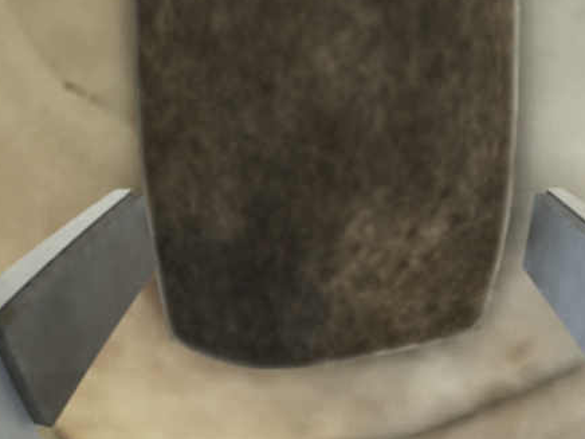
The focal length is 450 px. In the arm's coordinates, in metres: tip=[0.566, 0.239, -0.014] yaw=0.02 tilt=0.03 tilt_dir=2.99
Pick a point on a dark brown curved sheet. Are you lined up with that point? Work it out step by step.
Dark brown curved sheet: at (358, 6)
Spot straight below the gripper: (341, 206)
Gap right in the image ≈ 0.004 m
Gap up in the image ≈ 0.044 m
Image right, in the arm's axes = (cos(yaw), sin(yaw)) = (cos(0.02), sin(0.02)) = (1.000, 0.020)
Image up, in the arm's axes = (-sin(yaw), cos(yaw)) = (-0.020, 1.000)
Move = gap right · image right + gap up · image up = 0.004 · (1.000, 0.020) + 0.044 · (-0.020, 1.000) = (0.003, 0.044) m
Goal = tip + move = (0.566, 0.239) + (0.003, 0.044) = (0.569, 0.283) m
Distance to move = √(0.003² + 0.044²) = 0.044 m
Lined up (within 0.02 m)? 0.044 ≥ 0.02, so no
